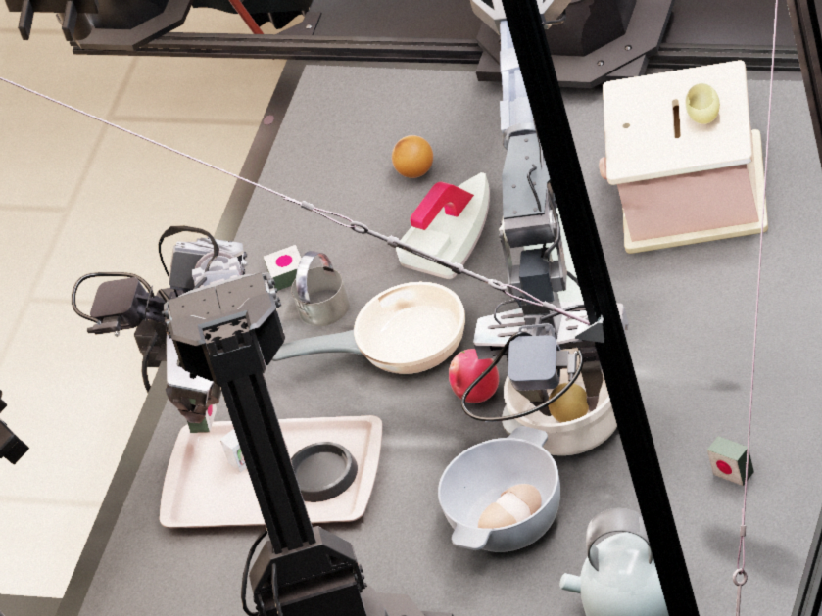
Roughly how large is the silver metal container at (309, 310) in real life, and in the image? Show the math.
Real size ≈ 8.1 cm
Edge pixels: (305, 253), (330, 324)
Apparent size = √((330 - 305)² + (324 - 253)²) = 75 px
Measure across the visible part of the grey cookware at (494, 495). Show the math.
Real size ≈ 11.8 cm
Edge pixels: (443, 512), (558, 475)
Apparent size = √((558 - 443)² + (512 - 475)²) = 121 px
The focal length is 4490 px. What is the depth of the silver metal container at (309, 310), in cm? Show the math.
Distance = focal length · real size / apparent size = 4490 · 8.1 / 75 = 484.9 cm
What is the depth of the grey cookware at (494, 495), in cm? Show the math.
Distance = focal length · real size / apparent size = 4490 · 11.8 / 121 = 437.9 cm
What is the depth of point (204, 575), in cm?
446.3
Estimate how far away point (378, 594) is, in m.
4.253
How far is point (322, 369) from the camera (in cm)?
463.0
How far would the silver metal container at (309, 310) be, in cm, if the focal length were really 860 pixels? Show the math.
Distance = focal length · real size / apparent size = 860 · 8.1 / 75 = 92.9 cm
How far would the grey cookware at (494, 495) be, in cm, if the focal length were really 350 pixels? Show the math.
Distance = focal length · real size / apparent size = 350 · 11.8 / 121 = 34.1 cm
